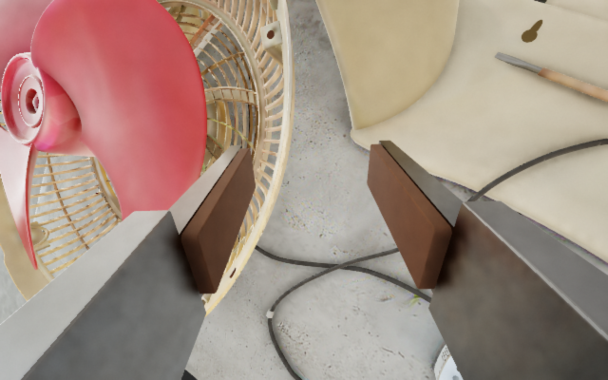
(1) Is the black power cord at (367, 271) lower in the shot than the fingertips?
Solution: Yes.
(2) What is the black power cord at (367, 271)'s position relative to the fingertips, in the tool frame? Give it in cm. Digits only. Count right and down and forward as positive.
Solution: 6.1, 15.9, 10.1
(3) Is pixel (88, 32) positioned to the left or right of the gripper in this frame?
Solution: left
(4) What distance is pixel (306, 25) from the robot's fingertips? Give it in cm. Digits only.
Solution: 27.2
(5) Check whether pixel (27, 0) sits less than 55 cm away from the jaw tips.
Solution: Yes.
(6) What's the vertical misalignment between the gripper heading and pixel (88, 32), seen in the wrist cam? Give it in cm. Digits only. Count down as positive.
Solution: -4.5
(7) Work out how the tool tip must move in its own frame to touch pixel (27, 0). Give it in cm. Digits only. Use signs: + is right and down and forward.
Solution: -22.1, -7.2, 16.2
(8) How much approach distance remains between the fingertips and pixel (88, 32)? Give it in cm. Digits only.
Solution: 8.8
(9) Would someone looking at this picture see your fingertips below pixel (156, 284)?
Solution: No.
